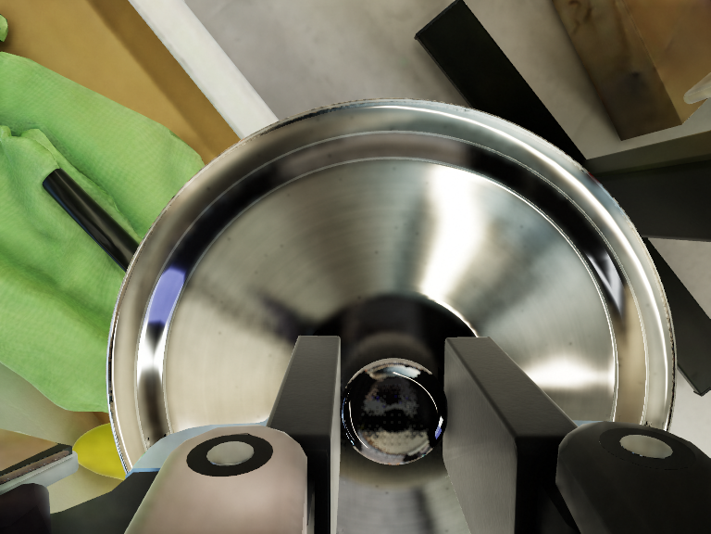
The spot at pixel (562,286) has a depth from the camera of 0.094m.
The distance from the camera to the spot at pixel (455,158) is 0.091m.
Taking depth into account, the spot at pixel (140,2) and the spot at pixel (278,56) are 0.576m apart.
In the depth comparison of the spot at pixel (132,42) and the spot at pixel (278,56), the closer one is the spot at pixel (132,42).
Measured point to point, the spot at pixel (455,158) and the spot at pixel (576,353) are 0.040m apart.
The distance of the spot at pixel (562,286) from the spot at pixel (132,42) is about 0.215m.
The depth of the spot at pixel (140,2) is 0.169m.
The depth at the spot at pixel (576,353) is 0.096m.
